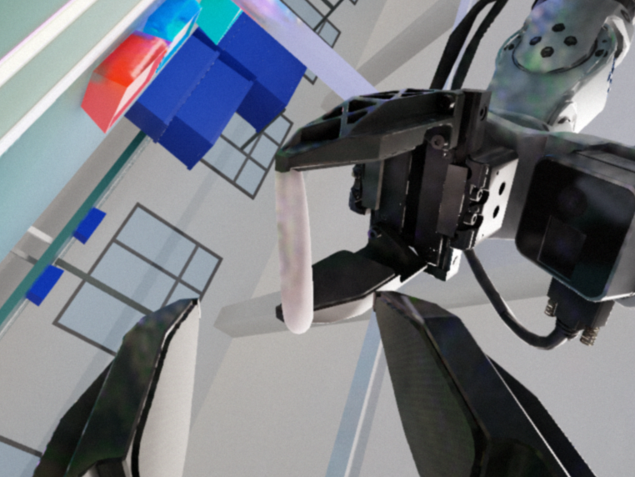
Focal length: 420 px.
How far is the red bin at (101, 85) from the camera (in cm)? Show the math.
Actual size ~ 18.6 cm
Edges: (88, 115), (154, 36)
Size in the image = sqrt((154 - 88)**2 + (115 - 36)**2) = 103 px
Distance = focal length * actual size / size in the image = 420 * 18.6 / 103 = 75.8 cm
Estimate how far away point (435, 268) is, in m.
0.18
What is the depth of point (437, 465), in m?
0.07
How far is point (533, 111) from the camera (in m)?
0.21
